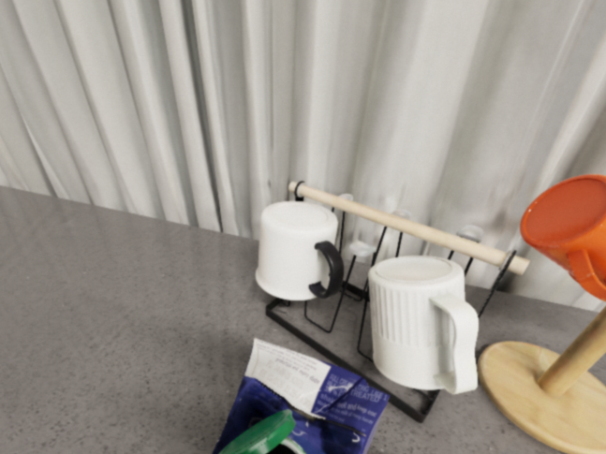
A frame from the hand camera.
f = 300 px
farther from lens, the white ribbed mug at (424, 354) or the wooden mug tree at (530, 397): wooden mug tree
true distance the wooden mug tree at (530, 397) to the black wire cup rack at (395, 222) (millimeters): 239
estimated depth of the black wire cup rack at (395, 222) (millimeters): 314
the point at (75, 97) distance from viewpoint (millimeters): 567
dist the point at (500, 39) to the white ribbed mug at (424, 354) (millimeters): 372
